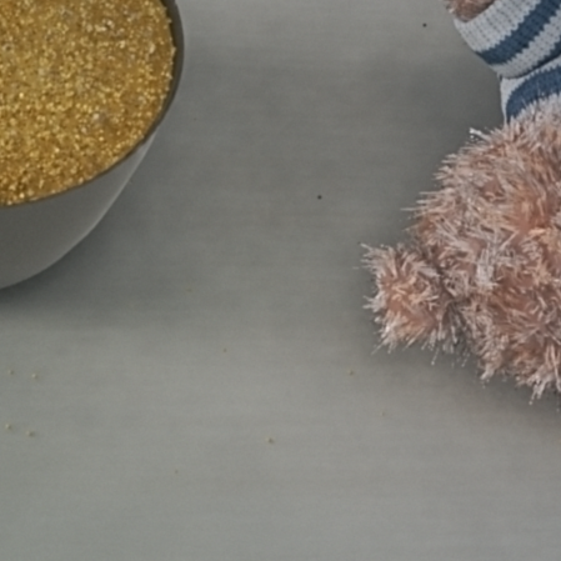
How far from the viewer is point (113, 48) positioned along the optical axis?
0.673m

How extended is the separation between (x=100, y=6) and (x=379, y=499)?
187 mm

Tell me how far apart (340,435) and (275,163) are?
0.116m

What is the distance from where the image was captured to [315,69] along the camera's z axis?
2.552 ft

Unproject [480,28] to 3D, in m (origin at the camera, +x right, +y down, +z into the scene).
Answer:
(0.068, -0.086, 0.694)

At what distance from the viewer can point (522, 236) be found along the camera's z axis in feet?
2.150

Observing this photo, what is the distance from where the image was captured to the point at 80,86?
26.11 inches

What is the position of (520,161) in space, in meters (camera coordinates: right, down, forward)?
(0.077, -0.038, 0.658)

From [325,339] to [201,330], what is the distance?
0.043 metres

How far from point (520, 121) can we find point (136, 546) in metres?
0.197

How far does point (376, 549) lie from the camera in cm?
66.0

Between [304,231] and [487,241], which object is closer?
[487,241]

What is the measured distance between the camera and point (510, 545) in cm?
67.0

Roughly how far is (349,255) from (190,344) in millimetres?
71

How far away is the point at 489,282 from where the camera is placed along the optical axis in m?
0.653

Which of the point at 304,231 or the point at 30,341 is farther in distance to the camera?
the point at 304,231

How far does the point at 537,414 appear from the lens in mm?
702

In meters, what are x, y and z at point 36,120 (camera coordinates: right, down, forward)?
(-0.078, -0.051, 0.656)

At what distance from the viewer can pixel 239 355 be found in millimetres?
695

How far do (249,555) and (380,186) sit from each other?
6.43 inches
